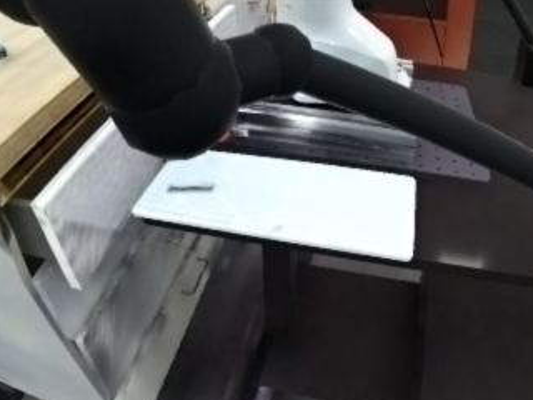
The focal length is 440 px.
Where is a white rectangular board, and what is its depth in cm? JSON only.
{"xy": [265, 184], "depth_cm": 55.6}
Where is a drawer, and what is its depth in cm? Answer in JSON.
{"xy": [150, 272], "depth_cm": 88.6}
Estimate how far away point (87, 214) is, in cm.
53.6
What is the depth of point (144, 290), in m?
0.87
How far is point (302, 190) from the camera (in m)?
0.54
